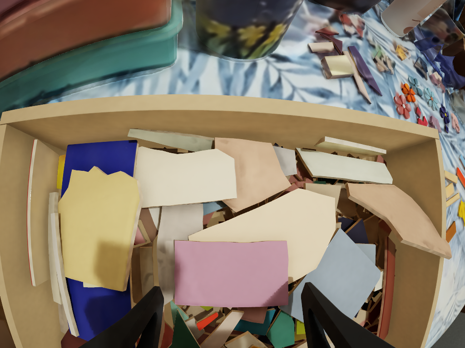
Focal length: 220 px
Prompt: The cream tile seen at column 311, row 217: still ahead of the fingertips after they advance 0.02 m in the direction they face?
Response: Yes.

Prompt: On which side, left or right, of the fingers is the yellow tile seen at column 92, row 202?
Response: Left.

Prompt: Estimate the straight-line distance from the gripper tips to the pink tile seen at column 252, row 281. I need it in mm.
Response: 16 mm.

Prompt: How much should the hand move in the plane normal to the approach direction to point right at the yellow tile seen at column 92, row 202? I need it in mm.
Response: 90 mm to the left, 41 mm up.

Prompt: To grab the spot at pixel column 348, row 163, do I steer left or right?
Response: Right.

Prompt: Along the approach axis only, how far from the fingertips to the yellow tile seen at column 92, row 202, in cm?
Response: 3.0 cm.

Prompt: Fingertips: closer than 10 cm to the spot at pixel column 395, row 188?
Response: No.

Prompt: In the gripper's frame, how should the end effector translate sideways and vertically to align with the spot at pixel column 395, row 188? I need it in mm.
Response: 141 mm to the right, 31 mm up.

